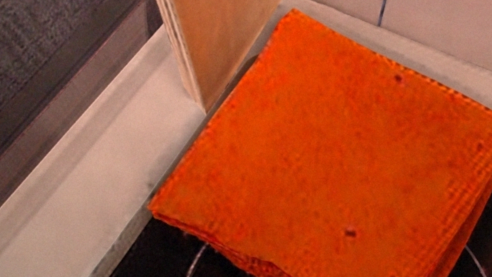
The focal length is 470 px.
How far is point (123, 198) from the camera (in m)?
0.181
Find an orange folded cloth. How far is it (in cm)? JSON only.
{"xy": [372, 231], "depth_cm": 15.9}
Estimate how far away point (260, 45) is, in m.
0.212
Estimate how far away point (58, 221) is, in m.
0.177
